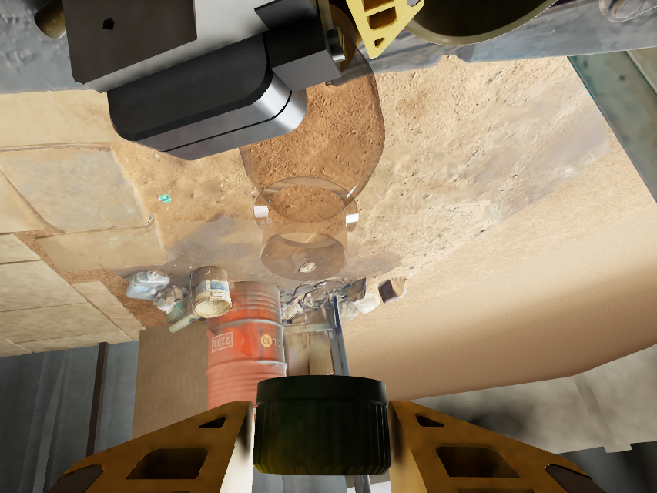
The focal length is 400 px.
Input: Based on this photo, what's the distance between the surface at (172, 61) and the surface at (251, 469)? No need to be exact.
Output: That's roughly 9 centimeters.
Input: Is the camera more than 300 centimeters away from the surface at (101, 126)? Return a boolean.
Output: False
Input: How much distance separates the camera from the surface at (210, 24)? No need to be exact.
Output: Its depth is about 7 centimeters.
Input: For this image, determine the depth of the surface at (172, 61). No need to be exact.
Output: I'd say 8 centimeters.
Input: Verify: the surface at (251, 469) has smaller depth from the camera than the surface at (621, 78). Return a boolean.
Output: True
